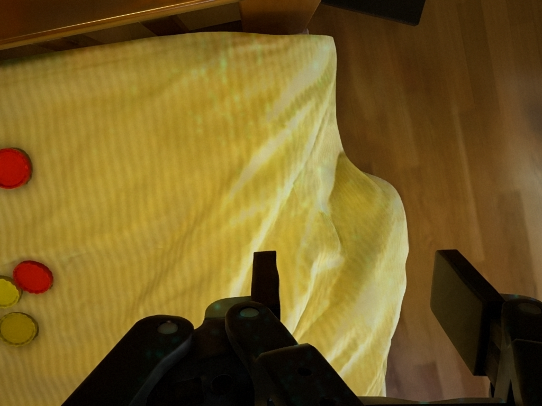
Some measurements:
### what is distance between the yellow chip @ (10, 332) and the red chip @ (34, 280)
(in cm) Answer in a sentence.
They're about 5.9 cm apart.

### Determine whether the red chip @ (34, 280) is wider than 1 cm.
Yes.

